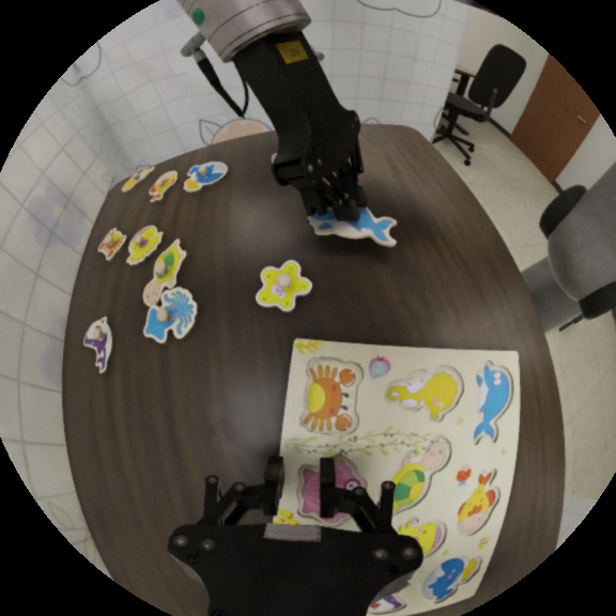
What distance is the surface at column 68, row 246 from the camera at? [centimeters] 21.8 centimeters
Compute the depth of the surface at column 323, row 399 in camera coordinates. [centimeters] 17.0 centimeters
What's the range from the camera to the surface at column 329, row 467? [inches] 4.1 inches
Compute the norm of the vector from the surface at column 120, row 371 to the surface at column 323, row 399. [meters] 0.204 meters
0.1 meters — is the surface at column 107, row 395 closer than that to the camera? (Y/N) N
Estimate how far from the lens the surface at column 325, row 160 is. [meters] 0.121 meters
